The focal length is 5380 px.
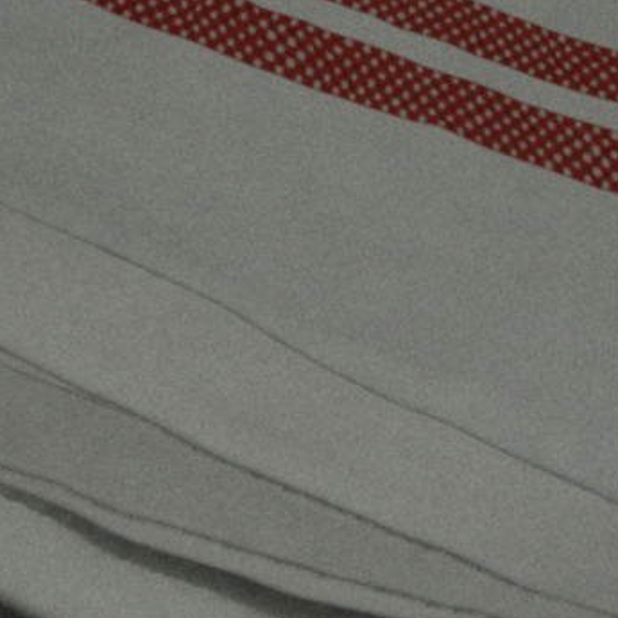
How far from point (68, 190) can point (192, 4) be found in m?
0.04

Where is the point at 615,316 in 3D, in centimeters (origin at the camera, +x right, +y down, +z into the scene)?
(3.5, 0.1, 60.6)

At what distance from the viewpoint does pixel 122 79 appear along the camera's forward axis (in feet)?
2.00

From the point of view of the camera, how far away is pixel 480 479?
23.06 inches

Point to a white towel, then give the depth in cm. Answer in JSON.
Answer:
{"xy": [421, 269], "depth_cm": 60.3}

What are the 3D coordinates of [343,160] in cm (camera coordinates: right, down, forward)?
(0.4, -1.7, 61.1)

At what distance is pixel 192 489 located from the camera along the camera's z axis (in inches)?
22.62

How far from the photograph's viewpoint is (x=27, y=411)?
1.883 feet

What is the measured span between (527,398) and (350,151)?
0.04 meters

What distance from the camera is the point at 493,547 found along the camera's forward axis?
0.58 meters

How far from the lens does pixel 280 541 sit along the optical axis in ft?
1.88

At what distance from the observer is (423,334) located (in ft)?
1.96

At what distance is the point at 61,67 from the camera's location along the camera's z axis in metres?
0.61
